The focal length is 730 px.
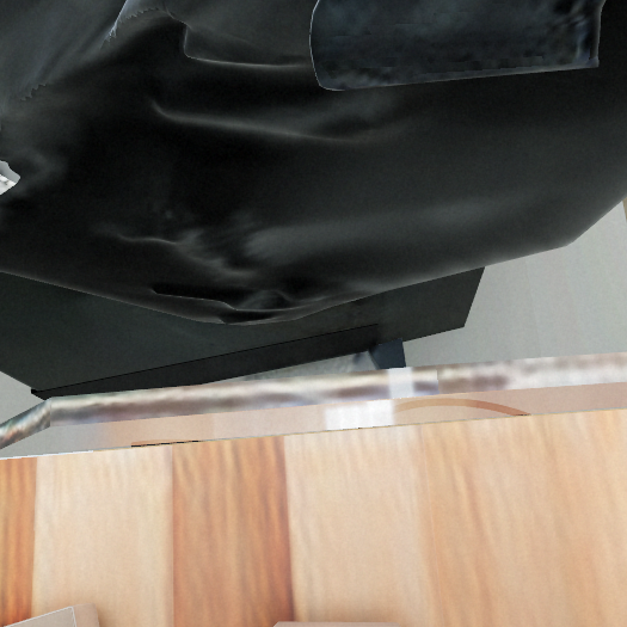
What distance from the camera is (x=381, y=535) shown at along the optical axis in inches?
6.61

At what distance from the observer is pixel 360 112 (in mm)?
283

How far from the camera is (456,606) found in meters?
0.162

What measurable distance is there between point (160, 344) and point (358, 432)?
449 mm

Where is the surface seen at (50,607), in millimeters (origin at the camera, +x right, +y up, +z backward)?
(-60, -67, -167)

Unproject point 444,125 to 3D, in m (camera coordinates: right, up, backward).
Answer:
(0.057, 0.081, -0.317)

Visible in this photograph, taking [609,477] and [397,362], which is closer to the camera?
[609,477]

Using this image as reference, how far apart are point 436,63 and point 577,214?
299 mm

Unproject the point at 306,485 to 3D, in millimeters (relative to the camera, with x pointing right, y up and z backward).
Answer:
(-2, -41, -173)

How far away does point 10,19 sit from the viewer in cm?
23.4

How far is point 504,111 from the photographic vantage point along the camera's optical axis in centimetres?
31.9

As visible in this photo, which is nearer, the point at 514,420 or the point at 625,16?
the point at 514,420

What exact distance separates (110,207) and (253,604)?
0.654ft

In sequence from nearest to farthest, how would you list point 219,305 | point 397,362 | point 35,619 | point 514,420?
point 35,619, point 514,420, point 219,305, point 397,362

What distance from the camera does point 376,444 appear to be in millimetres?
175

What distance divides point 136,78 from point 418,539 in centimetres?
17.2

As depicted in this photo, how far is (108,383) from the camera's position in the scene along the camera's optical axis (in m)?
0.676

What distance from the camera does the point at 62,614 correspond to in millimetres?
152

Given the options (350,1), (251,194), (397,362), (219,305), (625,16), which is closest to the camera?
(350,1)

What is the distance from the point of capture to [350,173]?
33.6 cm

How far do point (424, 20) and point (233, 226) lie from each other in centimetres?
17.1

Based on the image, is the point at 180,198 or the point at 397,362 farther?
the point at 397,362

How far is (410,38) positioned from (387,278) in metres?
0.298
